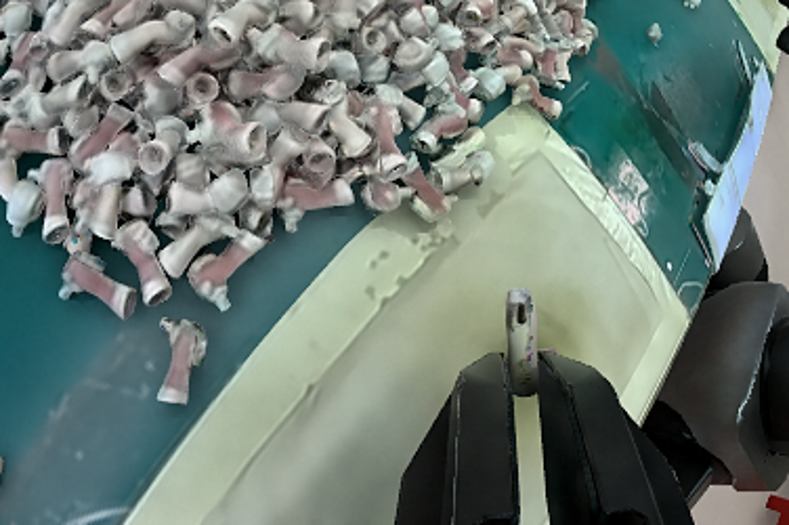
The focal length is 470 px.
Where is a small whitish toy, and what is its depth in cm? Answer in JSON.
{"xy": [527, 318], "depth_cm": 9.2}
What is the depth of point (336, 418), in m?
0.130
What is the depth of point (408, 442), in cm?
14.0
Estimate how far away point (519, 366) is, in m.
0.093
